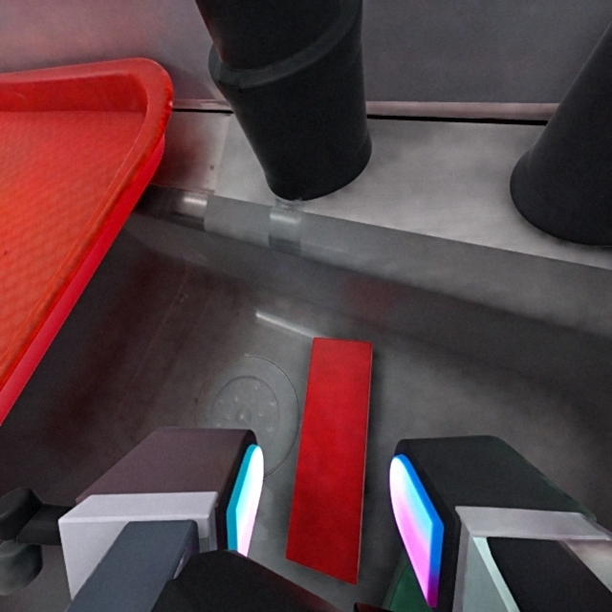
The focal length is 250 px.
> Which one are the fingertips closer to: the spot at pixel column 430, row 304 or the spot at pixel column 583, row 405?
spot at pixel column 430, row 304
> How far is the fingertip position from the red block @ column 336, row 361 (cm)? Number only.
4.4
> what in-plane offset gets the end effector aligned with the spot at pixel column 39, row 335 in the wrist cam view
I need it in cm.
left: 10.6; up: 3.3
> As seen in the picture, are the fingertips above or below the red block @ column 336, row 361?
below
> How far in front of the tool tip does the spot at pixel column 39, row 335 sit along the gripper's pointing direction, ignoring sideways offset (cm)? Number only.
1.9
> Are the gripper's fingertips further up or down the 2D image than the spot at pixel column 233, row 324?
down
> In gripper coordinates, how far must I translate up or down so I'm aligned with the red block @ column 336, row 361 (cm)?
up: 1.4
